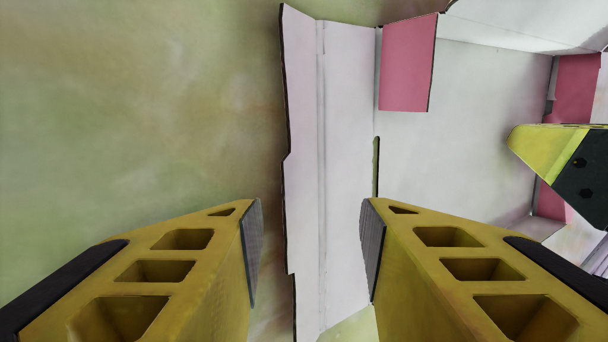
As seen in the photo, which lies farther from the camera: point <261, 160> or point <605, 64>?
Looks like point <605, 64>.
distance from camera to point <130, 143> (cm)?
Point <130, 143> sits about 8.6 cm away.
So how far away from us is point <43, 204> in this picture (cm)?
7.7 cm from the camera.
